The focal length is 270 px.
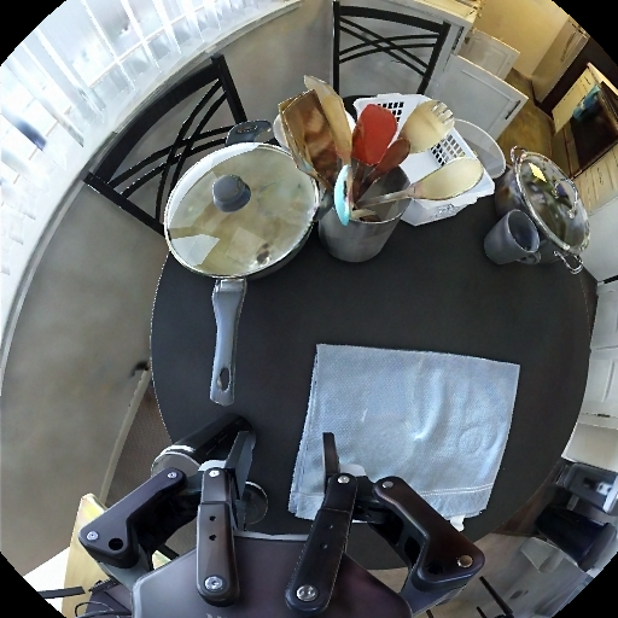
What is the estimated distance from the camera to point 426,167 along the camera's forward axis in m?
0.506

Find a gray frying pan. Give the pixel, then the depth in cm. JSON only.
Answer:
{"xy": [223, 290], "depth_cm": 40.6}

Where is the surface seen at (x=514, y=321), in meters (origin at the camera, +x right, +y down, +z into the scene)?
(0.429, 0.026, 0.451)

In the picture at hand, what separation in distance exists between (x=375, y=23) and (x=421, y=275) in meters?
1.326

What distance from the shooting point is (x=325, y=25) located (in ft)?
2.638

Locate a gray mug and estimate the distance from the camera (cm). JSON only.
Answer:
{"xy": [507, 244], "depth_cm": 39.4}

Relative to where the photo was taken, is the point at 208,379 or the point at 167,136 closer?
the point at 208,379

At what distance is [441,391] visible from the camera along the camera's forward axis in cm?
42.4

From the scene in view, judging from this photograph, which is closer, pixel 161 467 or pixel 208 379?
pixel 161 467

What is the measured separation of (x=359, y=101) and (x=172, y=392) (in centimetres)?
66.7

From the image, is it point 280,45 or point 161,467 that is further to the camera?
point 280,45

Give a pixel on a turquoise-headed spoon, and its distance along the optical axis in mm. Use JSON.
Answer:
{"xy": [343, 198], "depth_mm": 207}

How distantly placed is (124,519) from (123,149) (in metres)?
0.698

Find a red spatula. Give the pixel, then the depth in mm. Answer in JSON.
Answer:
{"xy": [368, 133], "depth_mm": 312}

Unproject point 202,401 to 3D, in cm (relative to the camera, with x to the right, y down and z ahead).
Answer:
(-19.1, 16.5, 43.9)

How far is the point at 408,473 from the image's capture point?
400mm

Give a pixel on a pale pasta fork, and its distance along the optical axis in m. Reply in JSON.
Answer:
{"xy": [421, 120], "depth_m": 0.277}

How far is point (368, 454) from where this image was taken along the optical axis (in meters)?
0.414

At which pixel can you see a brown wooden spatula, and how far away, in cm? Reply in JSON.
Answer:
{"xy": [298, 122], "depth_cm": 25.3}

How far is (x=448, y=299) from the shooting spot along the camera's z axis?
0.462m

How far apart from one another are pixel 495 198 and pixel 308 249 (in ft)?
1.499

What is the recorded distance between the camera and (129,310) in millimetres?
852

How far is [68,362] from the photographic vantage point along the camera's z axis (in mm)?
619
